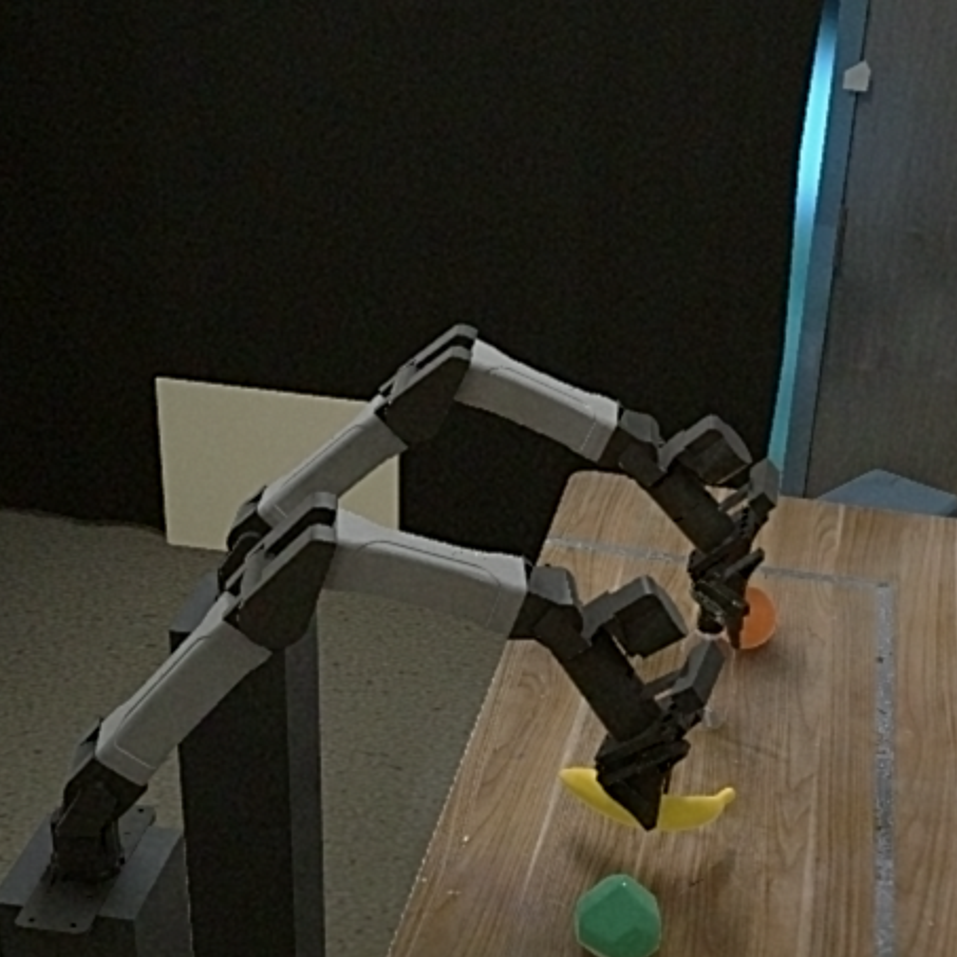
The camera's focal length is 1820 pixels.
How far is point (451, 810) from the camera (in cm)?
190.8
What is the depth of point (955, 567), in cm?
244.9
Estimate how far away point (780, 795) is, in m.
1.978
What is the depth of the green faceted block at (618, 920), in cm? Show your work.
Actual span: about 8.0 cm
Opposite edges: (593, 889), (646, 956)
Apparent span = sqrt((646 - 593)^2 + (956 - 889)^2) = 85 px
Depth = focal length * actual span / apparent span = 1820 * 8.0 / 85 = 171.3 cm
